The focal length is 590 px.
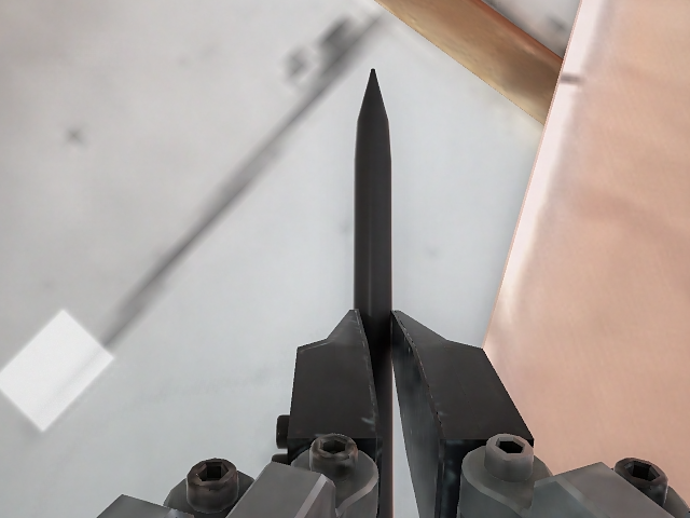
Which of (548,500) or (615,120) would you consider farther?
(615,120)

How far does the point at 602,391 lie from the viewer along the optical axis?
0.163 metres

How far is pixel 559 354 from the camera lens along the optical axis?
165 mm

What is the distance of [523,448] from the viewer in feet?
0.214

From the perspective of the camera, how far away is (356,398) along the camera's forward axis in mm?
83

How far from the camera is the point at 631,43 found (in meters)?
0.183

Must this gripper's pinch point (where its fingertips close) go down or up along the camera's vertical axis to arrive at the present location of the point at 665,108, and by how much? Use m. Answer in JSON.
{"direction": "up", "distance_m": 0.060}

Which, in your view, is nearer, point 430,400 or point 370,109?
point 430,400

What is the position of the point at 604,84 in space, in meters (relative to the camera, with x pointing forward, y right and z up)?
(0.180, 0.079, 0.053)

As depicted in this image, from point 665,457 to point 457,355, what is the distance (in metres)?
0.102

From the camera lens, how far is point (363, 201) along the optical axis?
136mm

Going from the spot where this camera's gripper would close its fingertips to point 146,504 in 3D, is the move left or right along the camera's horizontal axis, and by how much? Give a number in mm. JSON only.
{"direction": "left", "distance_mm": 23}

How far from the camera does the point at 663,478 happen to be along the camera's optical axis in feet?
0.198

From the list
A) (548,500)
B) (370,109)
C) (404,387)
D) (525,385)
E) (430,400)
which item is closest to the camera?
(548,500)

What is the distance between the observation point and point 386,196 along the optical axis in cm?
13.7

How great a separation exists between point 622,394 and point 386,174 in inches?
3.61

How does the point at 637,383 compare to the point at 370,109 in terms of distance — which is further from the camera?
the point at 637,383

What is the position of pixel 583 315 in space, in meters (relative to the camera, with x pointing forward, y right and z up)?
(0.167, 0.068, -0.016)

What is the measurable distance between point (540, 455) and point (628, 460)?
104 millimetres

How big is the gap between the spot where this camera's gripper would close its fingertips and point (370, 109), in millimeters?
50

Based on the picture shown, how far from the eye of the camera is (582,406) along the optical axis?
162 mm

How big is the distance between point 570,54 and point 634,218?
0.054m

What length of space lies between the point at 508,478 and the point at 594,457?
0.112 m

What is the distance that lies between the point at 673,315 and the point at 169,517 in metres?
0.161

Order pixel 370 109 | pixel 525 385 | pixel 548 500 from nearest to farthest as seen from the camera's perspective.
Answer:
1. pixel 548 500
2. pixel 370 109
3. pixel 525 385

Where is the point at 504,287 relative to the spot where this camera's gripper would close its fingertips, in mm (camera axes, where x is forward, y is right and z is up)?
(33, 39, 6)

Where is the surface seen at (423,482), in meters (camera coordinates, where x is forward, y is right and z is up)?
(0.086, 0.011, -0.033)
